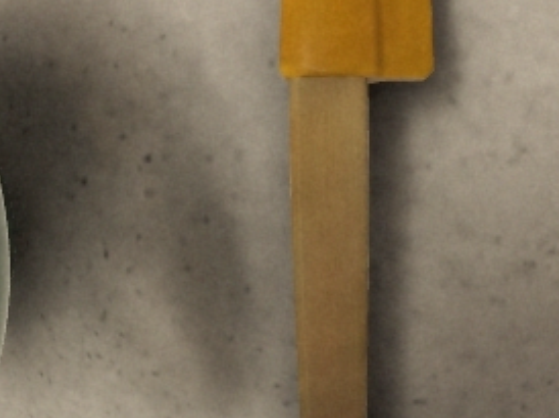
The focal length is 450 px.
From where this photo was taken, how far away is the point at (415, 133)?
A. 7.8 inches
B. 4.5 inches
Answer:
B. 4.5 inches
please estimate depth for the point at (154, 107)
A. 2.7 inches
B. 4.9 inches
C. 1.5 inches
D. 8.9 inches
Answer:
B. 4.9 inches
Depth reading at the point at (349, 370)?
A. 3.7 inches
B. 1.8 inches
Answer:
A. 3.7 inches
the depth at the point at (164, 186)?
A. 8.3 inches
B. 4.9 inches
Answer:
B. 4.9 inches
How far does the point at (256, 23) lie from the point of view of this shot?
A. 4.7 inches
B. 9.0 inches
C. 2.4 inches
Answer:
A. 4.7 inches
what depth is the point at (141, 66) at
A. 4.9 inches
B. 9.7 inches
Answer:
A. 4.9 inches
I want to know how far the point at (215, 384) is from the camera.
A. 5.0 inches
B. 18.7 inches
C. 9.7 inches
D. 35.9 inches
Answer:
A. 5.0 inches
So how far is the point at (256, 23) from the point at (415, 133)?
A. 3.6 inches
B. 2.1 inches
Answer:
B. 2.1 inches
